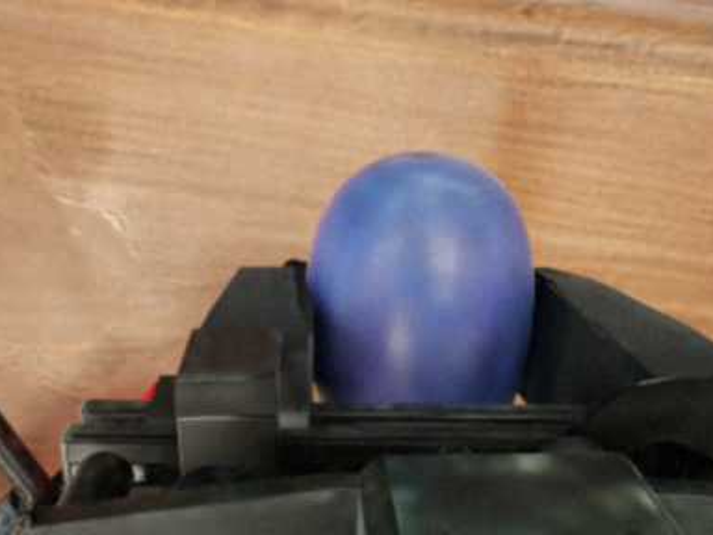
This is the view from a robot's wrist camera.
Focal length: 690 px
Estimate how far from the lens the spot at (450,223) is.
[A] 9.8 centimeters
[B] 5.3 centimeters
[A] 9.8 centimeters
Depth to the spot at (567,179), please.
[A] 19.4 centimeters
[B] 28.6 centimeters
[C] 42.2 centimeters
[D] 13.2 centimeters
[A] 19.4 centimeters
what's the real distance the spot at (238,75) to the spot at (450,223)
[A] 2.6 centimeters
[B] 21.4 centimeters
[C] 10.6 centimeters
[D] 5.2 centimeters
[C] 10.6 centimeters
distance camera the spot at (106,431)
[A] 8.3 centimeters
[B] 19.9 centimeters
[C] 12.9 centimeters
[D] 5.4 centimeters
[A] 8.3 centimeters
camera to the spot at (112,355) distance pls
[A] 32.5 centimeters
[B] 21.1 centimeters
[B] 21.1 centimeters
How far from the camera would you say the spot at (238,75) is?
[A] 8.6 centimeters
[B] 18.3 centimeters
[B] 18.3 centimeters
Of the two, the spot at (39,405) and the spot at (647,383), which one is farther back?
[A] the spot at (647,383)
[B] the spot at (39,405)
[B] the spot at (39,405)
